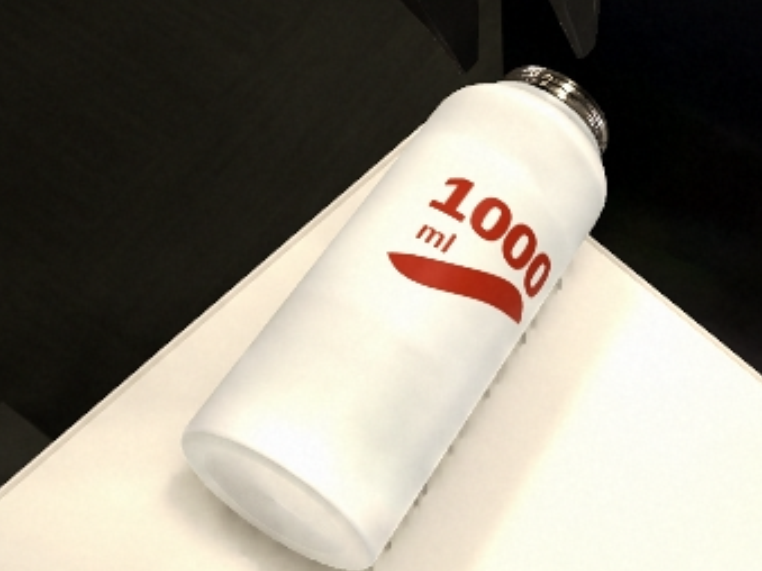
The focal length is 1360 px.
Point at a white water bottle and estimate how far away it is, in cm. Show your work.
Pixel: (450, 264)
Endpoints: (255, 525), (590, 98)
Size in the image = √((590 - 255)² + (525 - 98)²) = 543 px
Actual size ≈ 23.8 cm
Depth = focal length · actual size / size in the image = 1360 · 23.8 / 543 = 59.6 cm
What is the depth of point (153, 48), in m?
1.532
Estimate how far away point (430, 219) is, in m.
0.555
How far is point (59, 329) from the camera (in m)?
1.346
